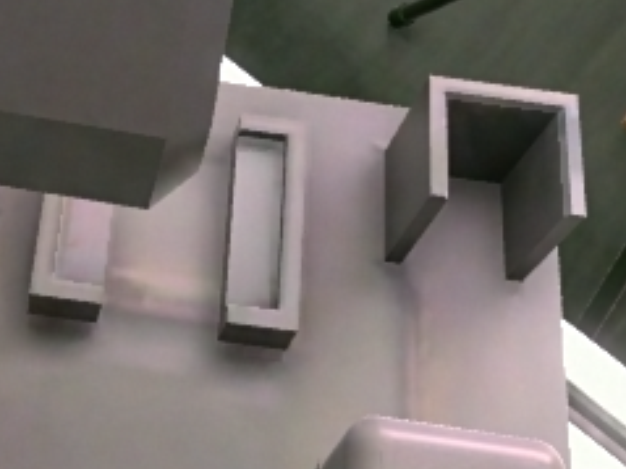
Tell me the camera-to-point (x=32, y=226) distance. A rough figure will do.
The distance between the lens and point (x=32, y=226) is 32 cm.
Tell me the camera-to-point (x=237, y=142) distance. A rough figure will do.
The distance between the lens and point (x=237, y=142) is 34 cm.
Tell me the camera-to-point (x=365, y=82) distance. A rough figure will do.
The distance between the lens and point (x=365, y=82) is 138 cm.
